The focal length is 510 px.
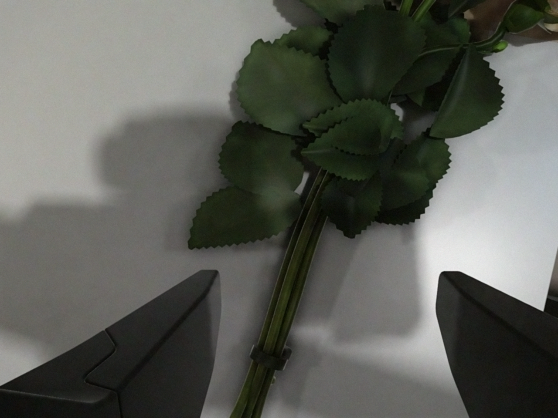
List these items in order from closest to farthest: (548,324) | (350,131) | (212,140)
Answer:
(548,324)
(350,131)
(212,140)

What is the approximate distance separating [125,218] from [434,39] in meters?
0.175

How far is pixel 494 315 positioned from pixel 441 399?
19.0 cm

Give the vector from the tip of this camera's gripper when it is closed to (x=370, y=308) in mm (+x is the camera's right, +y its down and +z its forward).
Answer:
(35, 31, 144)

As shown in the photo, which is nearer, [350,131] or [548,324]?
[548,324]

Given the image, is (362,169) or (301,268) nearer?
(362,169)

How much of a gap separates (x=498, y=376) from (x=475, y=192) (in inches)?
7.26

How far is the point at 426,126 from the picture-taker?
0.840 ft

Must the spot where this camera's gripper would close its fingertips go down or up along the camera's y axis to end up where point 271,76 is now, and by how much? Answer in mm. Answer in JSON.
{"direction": "up", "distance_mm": 77}

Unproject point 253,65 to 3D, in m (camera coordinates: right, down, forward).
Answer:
(-0.011, -0.063, 0.226)

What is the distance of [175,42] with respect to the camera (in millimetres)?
269

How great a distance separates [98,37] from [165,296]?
222 millimetres

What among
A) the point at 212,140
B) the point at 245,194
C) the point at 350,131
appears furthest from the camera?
the point at 212,140

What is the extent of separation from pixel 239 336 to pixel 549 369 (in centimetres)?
20.5

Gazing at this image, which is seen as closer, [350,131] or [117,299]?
[350,131]

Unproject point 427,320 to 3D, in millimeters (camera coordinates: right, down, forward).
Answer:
(73, 55, 254)

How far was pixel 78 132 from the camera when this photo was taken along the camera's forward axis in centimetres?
27.3

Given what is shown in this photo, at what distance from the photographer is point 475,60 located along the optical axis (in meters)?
0.215

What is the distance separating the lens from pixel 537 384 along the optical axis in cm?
7.2

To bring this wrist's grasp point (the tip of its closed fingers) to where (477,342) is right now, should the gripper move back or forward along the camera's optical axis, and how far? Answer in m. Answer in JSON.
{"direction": "back", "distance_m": 0.023}

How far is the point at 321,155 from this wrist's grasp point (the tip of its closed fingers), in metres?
0.107

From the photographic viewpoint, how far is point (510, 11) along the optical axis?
0.218m

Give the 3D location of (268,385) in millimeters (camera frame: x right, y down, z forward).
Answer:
(-5, 84, 243)

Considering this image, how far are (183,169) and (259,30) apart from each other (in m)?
0.082

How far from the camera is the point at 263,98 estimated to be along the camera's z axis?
22.5cm

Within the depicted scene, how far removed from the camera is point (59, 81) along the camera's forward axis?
27.4 centimetres

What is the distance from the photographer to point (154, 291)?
267 millimetres
